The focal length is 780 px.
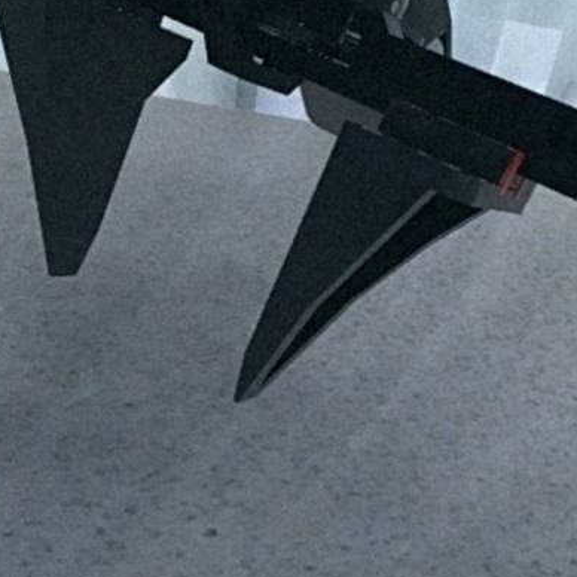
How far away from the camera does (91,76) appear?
0.210 m

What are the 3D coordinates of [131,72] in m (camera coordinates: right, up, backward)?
(-0.045, 0.061, -0.223)

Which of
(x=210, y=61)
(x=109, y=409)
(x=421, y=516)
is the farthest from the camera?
(x=109, y=409)

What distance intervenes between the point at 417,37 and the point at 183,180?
0.337 m

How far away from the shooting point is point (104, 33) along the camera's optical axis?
0.685ft

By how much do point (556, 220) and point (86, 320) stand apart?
0.345 meters

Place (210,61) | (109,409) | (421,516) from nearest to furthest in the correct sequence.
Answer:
1. (210,61)
2. (421,516)
3. (109,409)

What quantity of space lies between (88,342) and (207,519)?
0.114 metres

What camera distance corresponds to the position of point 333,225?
163 millimetres

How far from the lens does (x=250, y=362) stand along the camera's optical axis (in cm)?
19.1

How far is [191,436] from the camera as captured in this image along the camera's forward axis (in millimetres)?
293

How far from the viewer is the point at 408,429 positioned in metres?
0.316

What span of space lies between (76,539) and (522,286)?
29.7 cm

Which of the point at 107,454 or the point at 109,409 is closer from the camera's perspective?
the point at 107,454

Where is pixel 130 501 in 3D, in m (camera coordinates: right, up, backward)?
(-0.053, -0.071, -0.259)

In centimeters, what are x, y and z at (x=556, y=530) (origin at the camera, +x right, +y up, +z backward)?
(9.4, -8.5, -27.6)

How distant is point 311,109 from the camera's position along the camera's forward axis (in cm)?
27.1

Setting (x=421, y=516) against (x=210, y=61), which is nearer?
(x=210, y=61)

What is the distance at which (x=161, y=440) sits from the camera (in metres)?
0.288

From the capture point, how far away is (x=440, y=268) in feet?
1.491

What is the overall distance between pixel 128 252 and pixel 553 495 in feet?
0.798
